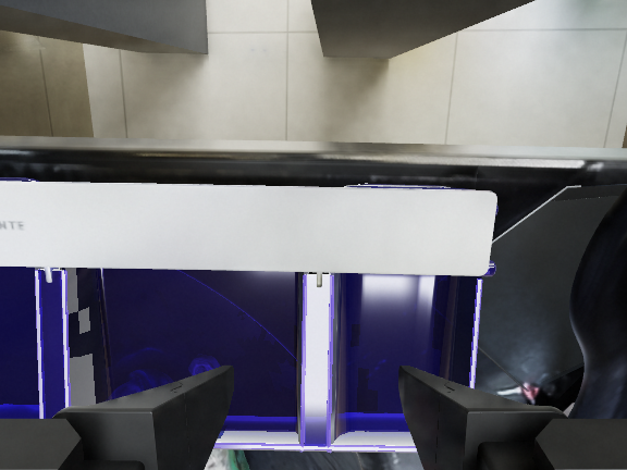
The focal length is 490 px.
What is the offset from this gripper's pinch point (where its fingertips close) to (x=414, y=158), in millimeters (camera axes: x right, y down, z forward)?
(44, -92, 15)

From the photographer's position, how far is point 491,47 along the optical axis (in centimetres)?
100.5

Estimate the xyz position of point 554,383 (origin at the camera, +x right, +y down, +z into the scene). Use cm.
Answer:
(13.0, 8.0, 26.0)

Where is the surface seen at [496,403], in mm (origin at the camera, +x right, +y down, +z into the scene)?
(51, 47, 135)

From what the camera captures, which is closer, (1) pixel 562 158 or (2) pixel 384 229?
(2) pixel 384 229

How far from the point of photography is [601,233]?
17.1 centimetres

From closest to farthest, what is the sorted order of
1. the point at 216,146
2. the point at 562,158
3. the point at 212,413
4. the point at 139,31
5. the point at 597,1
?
the point at 212,413, the point at 562,158, the point at 216,146, the point at 139,31, the point at 597,1

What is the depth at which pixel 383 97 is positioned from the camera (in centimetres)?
104.2

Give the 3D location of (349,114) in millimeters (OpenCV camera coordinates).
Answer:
(79, -261, 1056)

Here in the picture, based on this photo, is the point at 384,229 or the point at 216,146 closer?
the point at 384,229

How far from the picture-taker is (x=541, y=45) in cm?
100.1

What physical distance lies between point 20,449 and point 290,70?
1.00 m

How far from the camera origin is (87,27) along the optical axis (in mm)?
539

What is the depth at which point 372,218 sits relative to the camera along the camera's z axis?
0.20 m

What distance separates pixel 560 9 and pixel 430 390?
1.07m

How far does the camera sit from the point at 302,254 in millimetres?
201

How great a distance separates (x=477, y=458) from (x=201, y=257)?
0.415 feet

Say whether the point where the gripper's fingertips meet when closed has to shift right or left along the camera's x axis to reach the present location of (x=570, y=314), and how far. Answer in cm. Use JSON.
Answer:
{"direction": "right", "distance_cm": 10.2}

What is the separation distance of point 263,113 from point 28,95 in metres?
0.43

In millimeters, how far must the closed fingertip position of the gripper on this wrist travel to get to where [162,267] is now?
78

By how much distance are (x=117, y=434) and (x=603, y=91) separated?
1172 mm

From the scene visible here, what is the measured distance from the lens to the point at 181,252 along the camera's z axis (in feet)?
0.67

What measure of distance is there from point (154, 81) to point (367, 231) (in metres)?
0.98

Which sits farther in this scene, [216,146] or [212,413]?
[216,146]

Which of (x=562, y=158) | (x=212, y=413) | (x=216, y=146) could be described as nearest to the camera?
(x=212, y=413)

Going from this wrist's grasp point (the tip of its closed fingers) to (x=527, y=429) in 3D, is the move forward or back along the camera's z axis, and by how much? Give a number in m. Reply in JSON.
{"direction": "back", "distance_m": 0.075}

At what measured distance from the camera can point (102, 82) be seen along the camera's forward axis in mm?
1053
